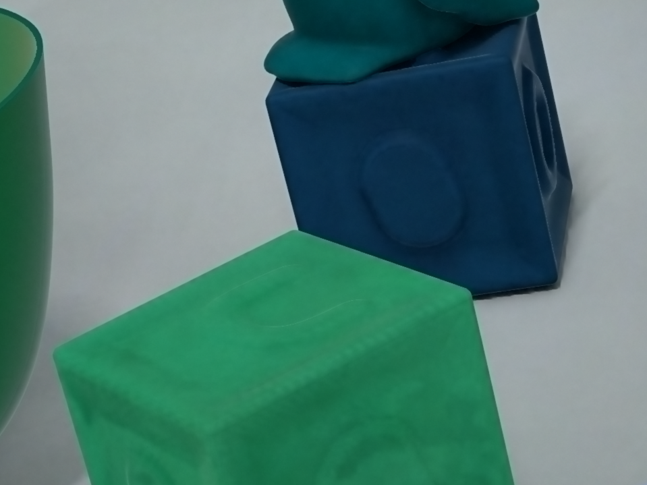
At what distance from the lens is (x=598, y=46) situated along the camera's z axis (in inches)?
25.64

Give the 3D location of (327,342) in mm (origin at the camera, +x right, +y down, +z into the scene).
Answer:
(1, 16, 386)

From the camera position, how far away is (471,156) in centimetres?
50.5

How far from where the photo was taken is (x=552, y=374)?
47.6 cm

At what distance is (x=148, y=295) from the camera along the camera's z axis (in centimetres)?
56.3

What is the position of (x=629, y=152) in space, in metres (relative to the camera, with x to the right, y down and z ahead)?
(0.075, -0.022, 0.575)

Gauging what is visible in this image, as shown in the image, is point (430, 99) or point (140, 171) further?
point (140, 171)

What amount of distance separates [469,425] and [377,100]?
4.79 inches

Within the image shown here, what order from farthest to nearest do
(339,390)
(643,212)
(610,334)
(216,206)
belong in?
(216,206) > (643,212) > (610,334) > (339,390)

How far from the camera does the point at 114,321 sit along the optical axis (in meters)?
0.413

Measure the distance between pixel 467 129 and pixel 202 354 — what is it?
0.128 meters

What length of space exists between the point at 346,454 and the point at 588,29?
0.308 meters

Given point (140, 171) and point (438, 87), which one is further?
point (140, 171)

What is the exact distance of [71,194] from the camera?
25.24 inches

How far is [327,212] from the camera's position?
515 millimetres

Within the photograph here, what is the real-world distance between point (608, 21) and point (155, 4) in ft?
0.616

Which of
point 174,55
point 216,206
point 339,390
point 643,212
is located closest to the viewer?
point 339,390

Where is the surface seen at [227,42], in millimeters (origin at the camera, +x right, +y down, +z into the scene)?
(-30, -63, 736)

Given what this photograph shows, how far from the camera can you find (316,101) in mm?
503

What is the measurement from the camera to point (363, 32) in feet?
1.649

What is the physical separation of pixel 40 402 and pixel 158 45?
24.9 centimetres

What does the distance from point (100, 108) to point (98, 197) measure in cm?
7.5

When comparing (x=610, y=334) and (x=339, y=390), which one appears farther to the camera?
(x=610, y=334)
